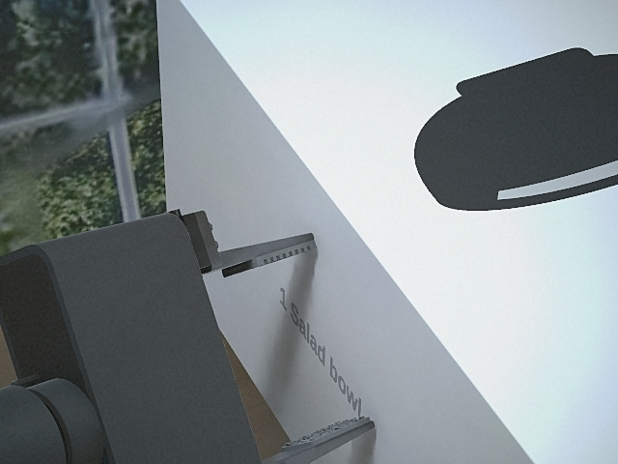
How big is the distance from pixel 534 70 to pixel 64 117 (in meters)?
0.534

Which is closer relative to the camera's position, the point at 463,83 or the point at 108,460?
the point at 108,460

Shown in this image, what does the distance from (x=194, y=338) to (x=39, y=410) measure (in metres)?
0.083

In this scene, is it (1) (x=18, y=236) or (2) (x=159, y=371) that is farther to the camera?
(1) (x=18, y=236)

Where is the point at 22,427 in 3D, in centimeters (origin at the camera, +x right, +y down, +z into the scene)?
(-10.6, 7.2, 61.5)

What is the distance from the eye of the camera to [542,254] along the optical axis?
698 mm

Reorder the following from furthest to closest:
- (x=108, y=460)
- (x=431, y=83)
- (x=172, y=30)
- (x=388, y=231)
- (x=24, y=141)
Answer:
(x=24, y=141)
(x=172, y=30)
(x=431, y=83)
(x=388, y=231)
(x=108, y=460)

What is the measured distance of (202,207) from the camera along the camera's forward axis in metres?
0.900

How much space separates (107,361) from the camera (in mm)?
648

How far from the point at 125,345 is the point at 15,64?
59.0 centimetres

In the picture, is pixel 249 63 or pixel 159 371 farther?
pixel 249 63

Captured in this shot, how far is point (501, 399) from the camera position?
0.637 metres

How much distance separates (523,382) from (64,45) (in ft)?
2.142

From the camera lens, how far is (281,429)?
1193mm

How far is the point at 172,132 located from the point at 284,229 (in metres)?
0.145

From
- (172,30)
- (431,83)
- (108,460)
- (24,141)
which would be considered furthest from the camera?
(24,141)

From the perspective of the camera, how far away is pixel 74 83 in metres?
1.229

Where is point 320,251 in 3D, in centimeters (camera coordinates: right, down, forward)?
(0.5, 0.9, 75.5)

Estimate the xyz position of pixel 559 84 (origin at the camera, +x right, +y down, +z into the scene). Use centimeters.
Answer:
(11.8, -7.0, 78.5)

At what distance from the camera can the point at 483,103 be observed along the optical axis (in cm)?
77.3

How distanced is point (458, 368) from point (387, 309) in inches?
2.31

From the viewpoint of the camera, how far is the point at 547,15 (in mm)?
827

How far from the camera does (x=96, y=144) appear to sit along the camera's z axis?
4.150 feet
